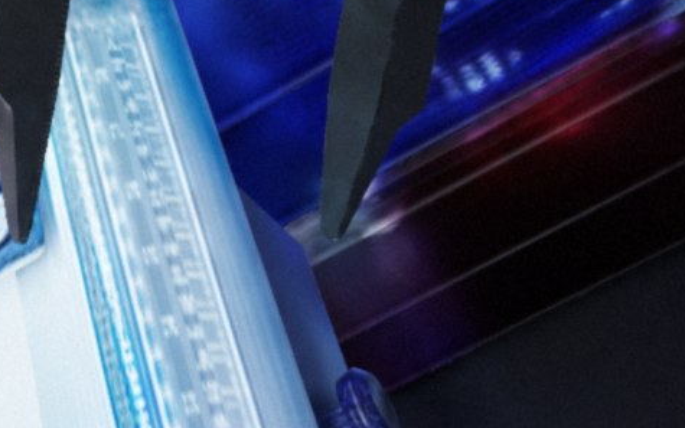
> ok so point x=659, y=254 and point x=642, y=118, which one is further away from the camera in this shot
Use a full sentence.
Out of point x=659, y=254 and point x=642, y=118, the one further from the camera is point x=659, y=254.
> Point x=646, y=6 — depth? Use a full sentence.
The distance from the camera to point x=646, y=6 is 77.4 centimeters.
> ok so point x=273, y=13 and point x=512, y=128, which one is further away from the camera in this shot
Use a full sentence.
From the camera's viewpoint, the farther of point x=273, y=13 and point x=512, y=128 is point x=512, y=128.
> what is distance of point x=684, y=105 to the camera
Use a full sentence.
The camera is separated from point x=684, y=105 by 87.7 centimeters.
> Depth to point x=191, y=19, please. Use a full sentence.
The z-distance from the camera to point x=191, y=19 is 66.2 centimeters.
